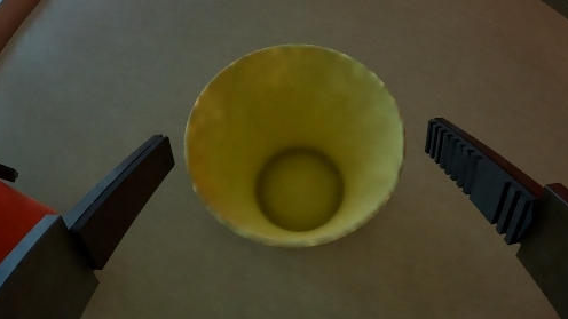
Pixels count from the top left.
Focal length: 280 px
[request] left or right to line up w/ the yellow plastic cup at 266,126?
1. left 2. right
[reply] 1
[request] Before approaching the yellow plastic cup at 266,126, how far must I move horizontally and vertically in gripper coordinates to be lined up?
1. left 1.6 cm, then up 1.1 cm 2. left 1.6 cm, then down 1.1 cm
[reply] 2
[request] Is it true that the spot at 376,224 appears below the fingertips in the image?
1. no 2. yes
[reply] 2
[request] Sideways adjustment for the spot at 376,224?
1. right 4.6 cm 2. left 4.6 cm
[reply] 1
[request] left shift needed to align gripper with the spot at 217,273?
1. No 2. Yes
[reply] 2
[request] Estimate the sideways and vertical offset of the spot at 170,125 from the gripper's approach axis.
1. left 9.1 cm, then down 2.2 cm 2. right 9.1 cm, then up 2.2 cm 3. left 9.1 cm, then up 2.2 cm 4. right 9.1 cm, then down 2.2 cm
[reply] 1
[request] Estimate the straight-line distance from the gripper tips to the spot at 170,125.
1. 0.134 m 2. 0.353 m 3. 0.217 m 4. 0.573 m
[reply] 1
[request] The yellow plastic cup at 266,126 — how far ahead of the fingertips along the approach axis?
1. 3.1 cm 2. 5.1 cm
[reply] 2
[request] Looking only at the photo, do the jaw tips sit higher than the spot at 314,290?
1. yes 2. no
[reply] 1
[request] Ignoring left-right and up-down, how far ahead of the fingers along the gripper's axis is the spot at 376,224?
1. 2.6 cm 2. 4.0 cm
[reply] 2
